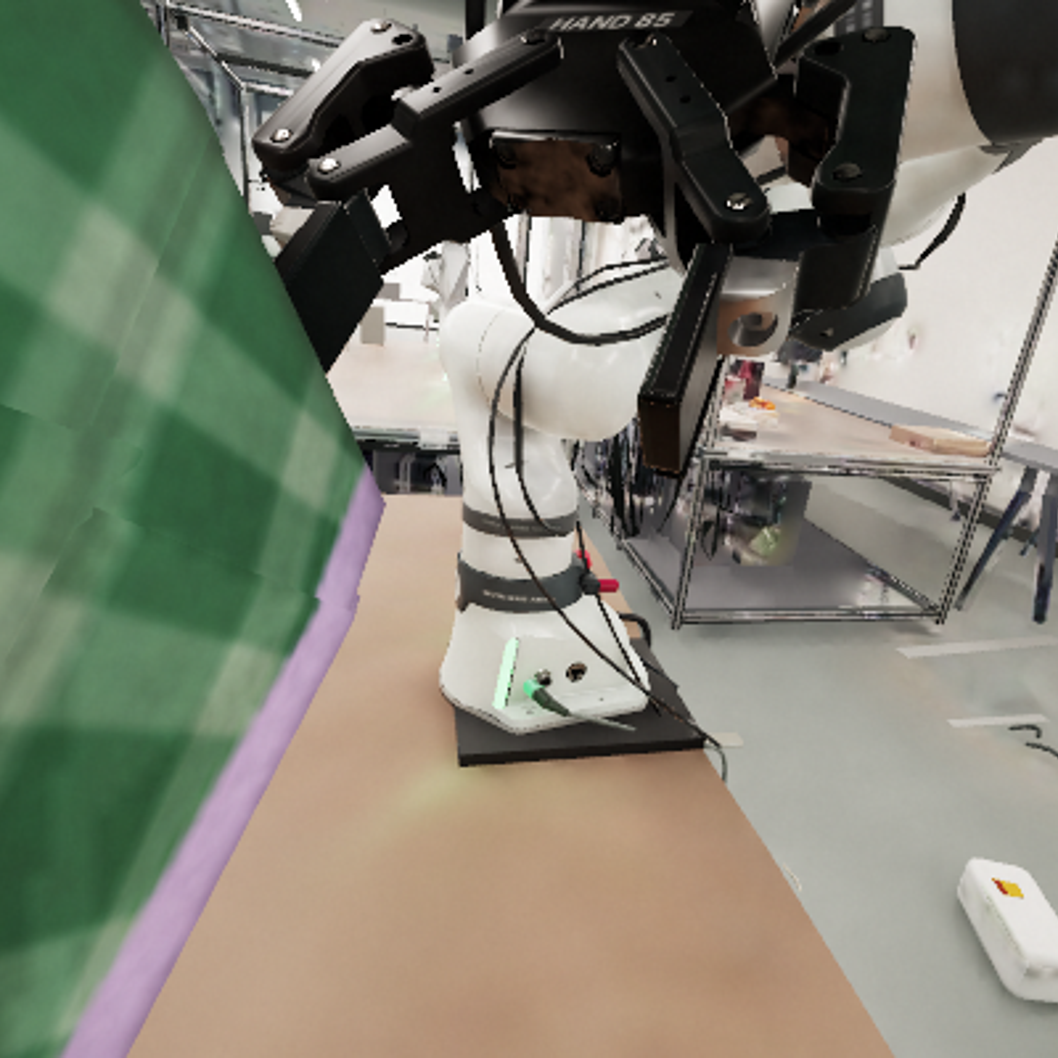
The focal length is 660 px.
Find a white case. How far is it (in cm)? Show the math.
Position in the image: (1051, 958)
Opposite edges: (987, 951), (1052, 910)
Size in pixels = sqrt((1052 - 987)^2 + (951 - 910)^2) = 77 px
Physical size ≈ 15.4 cm
Distance from the camera = focal length * physical size / size in pixels = 660 * 15.4 / 77 = 132.0 cm
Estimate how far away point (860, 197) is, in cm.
11.7
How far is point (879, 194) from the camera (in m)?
0.117
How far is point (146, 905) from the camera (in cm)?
9.8
